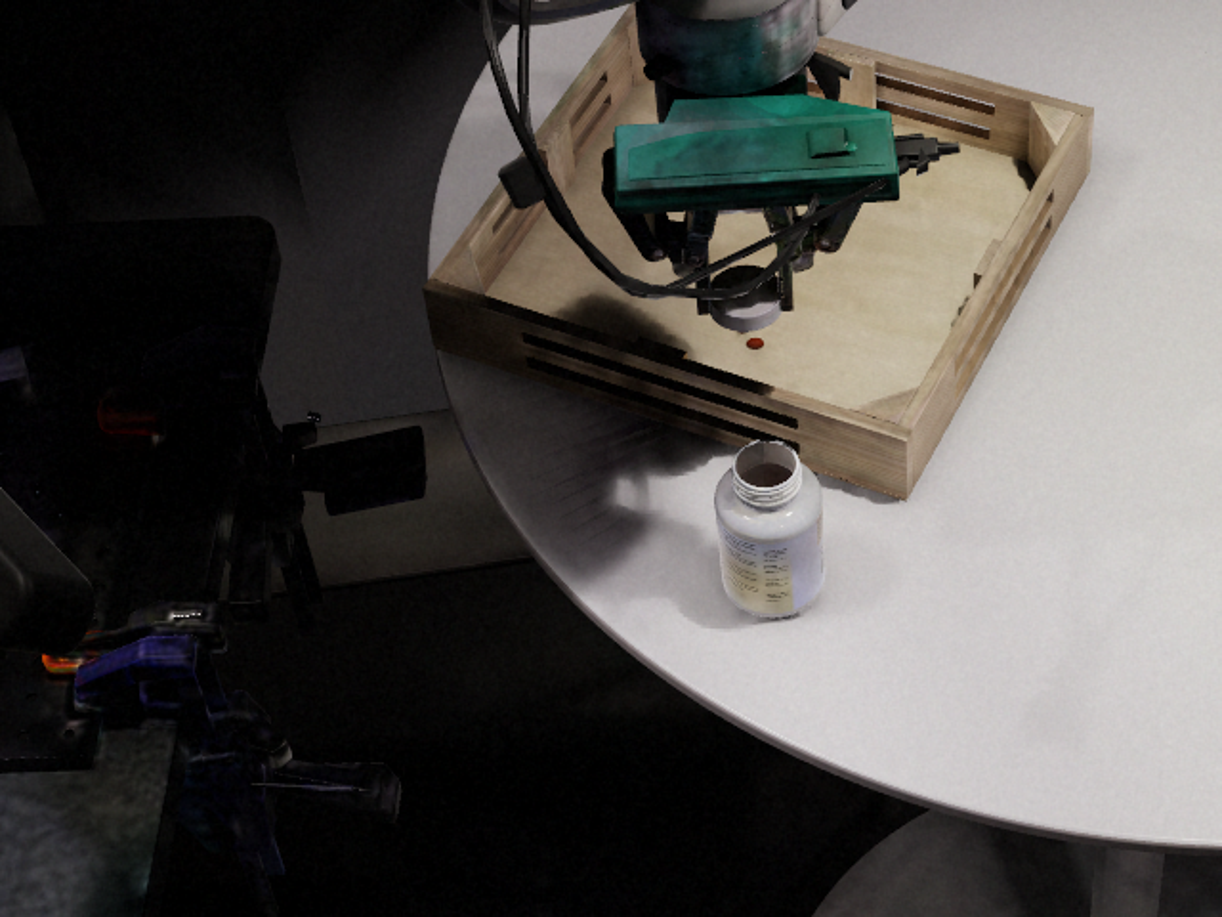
Question: Can you estimate how wide the white bottle near (757, 530) actually is?
Answer: 0.05 metres

